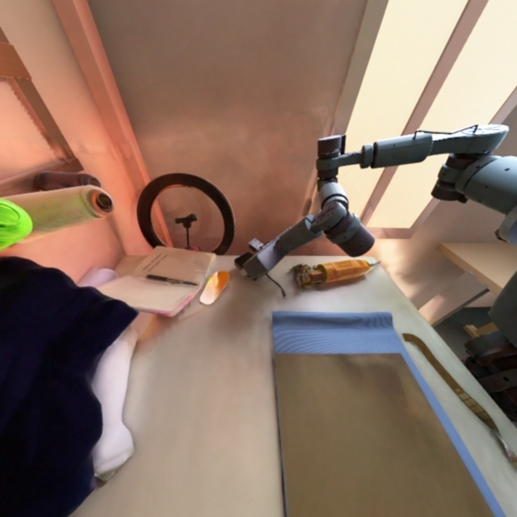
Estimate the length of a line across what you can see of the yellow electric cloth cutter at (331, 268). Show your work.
True size ≈ 24.9 cm
Edge pixels: (293, 279), (366, 260)
Apparent size = √((366 − 293)² + (279 − 260)²) = 75 px
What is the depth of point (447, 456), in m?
0.273
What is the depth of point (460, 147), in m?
0.399
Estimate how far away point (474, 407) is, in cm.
32.0
